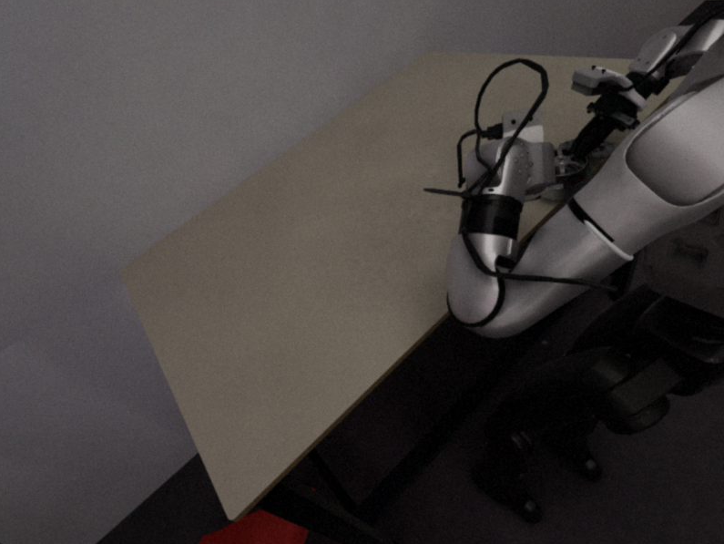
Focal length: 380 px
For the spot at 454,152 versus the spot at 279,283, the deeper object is the spot at 454,152.
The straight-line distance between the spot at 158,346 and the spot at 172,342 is 34 mm.
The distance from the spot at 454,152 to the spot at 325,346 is 543 mm.
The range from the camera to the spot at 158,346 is 753 mm.
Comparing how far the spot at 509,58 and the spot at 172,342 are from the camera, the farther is the spot at 509,58.
